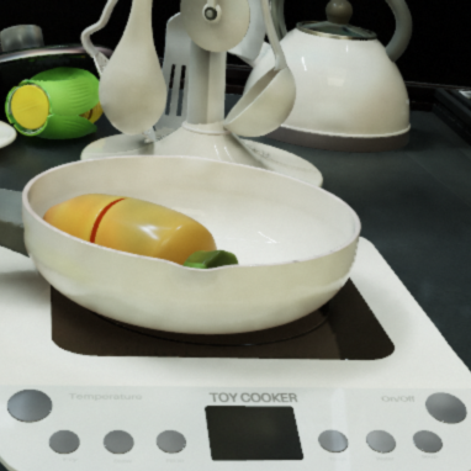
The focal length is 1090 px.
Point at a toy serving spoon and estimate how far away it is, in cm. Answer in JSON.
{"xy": [132, 112], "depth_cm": 58.6}
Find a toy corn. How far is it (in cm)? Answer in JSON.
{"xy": [35, 114], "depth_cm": 64.4}
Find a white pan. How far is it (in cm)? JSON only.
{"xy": [282, 275], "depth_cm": 34.0}
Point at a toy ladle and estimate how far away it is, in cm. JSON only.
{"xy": [269, 110], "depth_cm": 59.6}
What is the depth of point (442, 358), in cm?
36.9
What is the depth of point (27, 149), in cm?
64.5
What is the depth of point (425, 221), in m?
0.617
